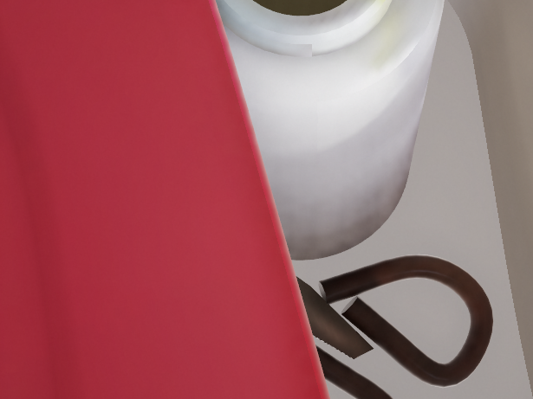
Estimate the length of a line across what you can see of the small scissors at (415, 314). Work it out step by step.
Real span ≈ 3.7 cm
Endpoints: (318, 281), (490, 340)
Apparent span = √((490 − 318)² + (340 − 281)²) = 182 px
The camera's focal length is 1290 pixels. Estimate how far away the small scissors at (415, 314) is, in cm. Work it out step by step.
Distance from the camera = focal length × real span ÷ apparent span = 1290 × 3.7 ÷ 182 = 26.2 cm
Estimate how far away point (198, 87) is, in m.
0.110
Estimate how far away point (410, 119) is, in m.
0.199
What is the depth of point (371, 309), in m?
0.259
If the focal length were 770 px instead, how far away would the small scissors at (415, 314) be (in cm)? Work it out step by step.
Distance from the camera = focal length × real span ÷ apparent span = 770 × 3.7 ÷ 182 = 15.7 cm
